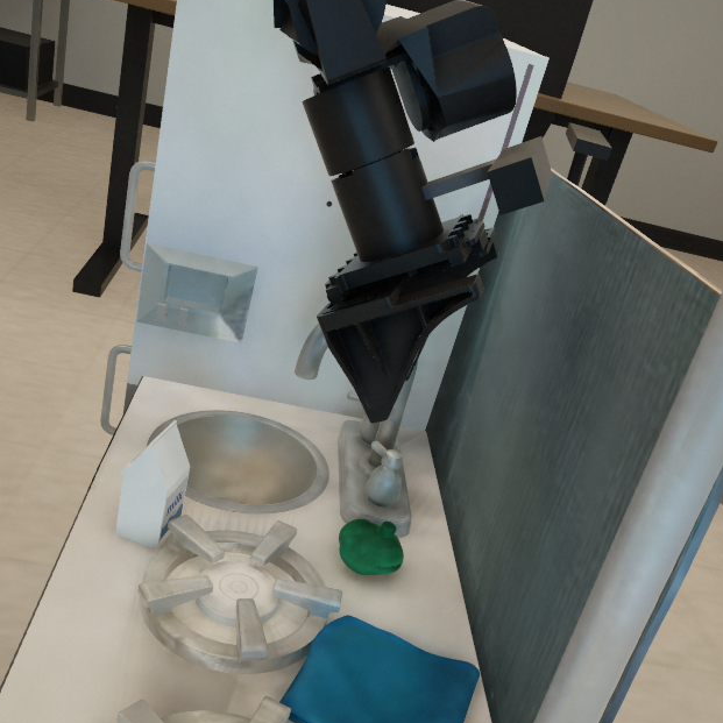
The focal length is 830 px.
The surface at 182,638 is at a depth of 51 centimetres.
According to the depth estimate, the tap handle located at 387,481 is 68 centimetres from the camera.
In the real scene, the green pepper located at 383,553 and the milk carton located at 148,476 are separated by 18 centimetres, point to point.
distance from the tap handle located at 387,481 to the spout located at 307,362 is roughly 12 centimetres
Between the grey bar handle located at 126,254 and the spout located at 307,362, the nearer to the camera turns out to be the spout.
